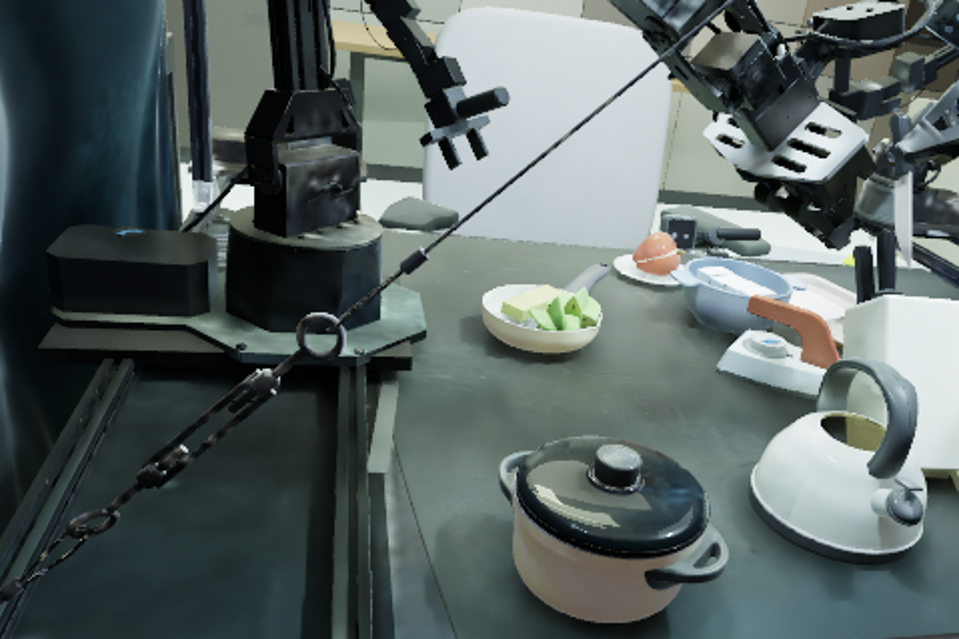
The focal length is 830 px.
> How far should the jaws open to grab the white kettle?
around 11.2 centimetres
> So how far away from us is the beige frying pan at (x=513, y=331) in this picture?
around 76.1 centimetres
